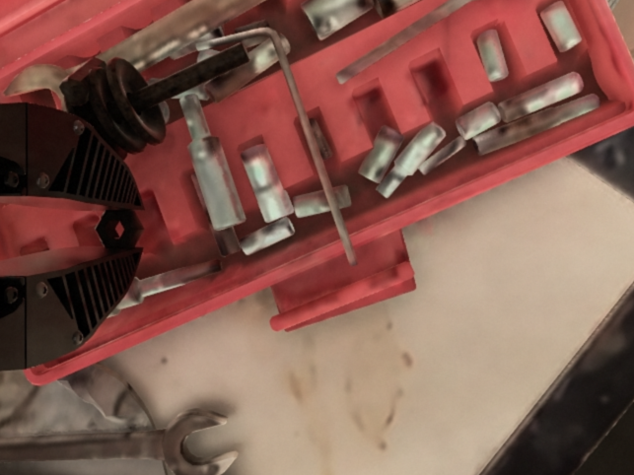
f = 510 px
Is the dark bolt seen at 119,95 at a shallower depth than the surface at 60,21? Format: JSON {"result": true}
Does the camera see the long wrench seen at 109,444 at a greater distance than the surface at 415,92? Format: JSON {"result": true}
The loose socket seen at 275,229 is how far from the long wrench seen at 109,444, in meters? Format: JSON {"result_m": 0.114}
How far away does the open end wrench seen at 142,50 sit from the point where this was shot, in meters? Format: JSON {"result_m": 0.184}
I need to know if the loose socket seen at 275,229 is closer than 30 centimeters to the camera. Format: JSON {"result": true}
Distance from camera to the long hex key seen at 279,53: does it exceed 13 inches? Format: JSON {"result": false}
